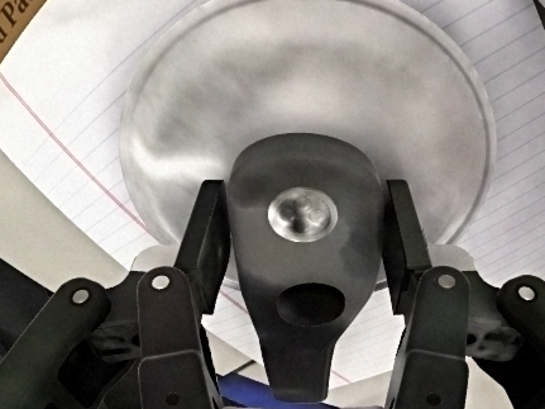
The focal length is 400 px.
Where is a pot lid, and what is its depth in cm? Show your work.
Position in the image: (242, 90)
Opposite edges: (155, 42), (383, 234)
Apparent size = √((383 − 155)² + (234 − 42)²) = 298 px
True size ≈ 8.6 cm
Depth = focal length × true size ÷ apparent size = 400 × 8.6 ÷ 298 = 11.5 cm
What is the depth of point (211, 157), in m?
0.117
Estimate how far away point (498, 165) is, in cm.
15.0
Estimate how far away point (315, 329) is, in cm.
14.5
